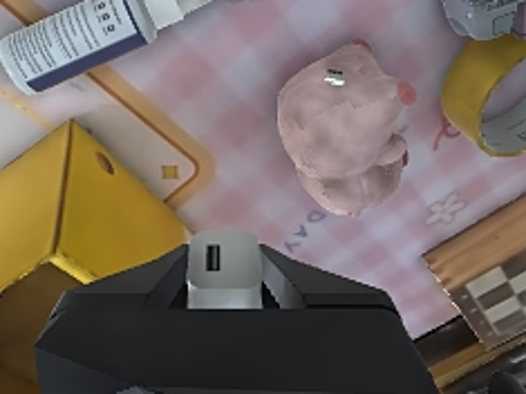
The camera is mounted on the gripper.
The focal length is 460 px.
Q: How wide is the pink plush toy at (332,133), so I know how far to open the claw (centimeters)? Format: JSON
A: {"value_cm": 7.4}
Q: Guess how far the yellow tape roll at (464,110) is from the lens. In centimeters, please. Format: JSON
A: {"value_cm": 30.5}
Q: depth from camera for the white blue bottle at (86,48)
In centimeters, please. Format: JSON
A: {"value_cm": 22.9}
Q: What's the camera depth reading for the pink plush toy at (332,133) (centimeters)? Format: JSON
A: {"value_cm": 24.6}
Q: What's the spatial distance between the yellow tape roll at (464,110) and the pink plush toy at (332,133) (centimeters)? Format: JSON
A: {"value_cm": 12.0}
